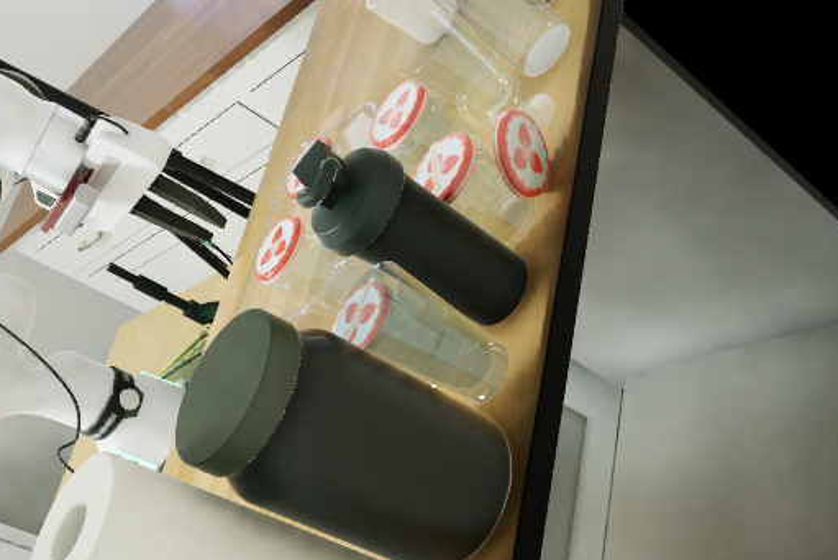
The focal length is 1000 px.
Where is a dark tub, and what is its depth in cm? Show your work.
Pixel: (358, 432)
Endpoints: (341, 539), (420, 379)
Size in the image = sqrt((420 - 341)**2 + (539 - 379)**2) = 178 px
Physical size ~ 13.1 cm
Depth = focal length * physical size / size in the image = 1000 * 13.1 / 178 = 73.6 cm
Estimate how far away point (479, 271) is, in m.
0.845
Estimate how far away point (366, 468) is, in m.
0.696
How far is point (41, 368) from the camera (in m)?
1.553
